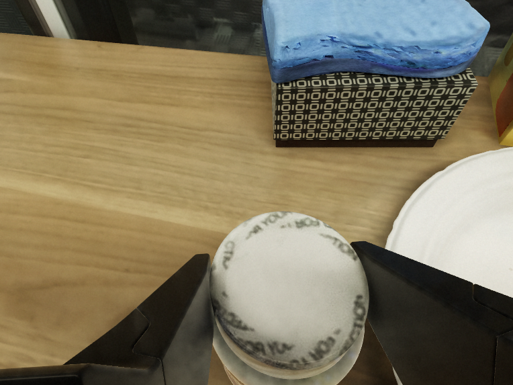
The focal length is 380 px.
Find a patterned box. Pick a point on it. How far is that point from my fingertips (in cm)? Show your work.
Where the fingertips would meet: pixel (272, 266), depth ≈ 10.8 cm
Patterned box: pixel (436, 105), depth ≈ 22.1 cm
Forward = object depth - fingertip depth = 22.1 - 10.8 = 11.3 cm
Right of the fingertips ≈ 11.5 cm
Down from the fingertips ≈ -6.0 cm
Straight-line distance = √(forward² + right² + down²) = √(11.3² + 11.5² + (-6.0)²) = 17.2 cm
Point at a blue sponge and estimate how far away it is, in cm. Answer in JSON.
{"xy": [401, 31], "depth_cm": 20.1}
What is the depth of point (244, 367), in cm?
10.0
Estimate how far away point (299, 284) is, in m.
0.094
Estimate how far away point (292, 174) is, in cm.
25.3
